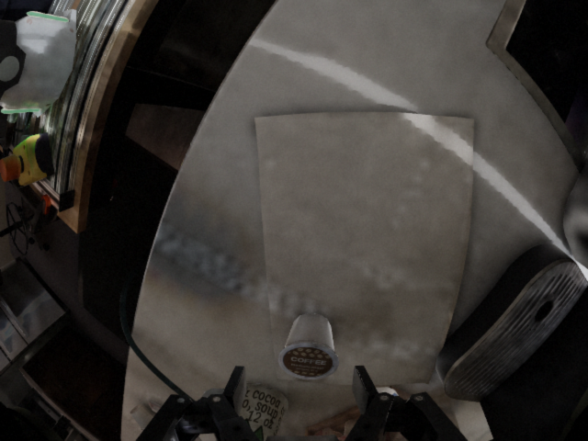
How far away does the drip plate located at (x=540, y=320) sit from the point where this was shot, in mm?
~159 millimetres

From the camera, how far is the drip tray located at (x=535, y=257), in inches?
~6.3 inches

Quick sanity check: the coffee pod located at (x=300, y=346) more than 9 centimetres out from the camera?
yes

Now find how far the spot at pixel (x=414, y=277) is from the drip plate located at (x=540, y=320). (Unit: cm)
~16.7 centimetres

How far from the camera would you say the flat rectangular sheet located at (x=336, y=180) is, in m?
~0.180 metres

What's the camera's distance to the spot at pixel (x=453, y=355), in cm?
~19.4 centimetres

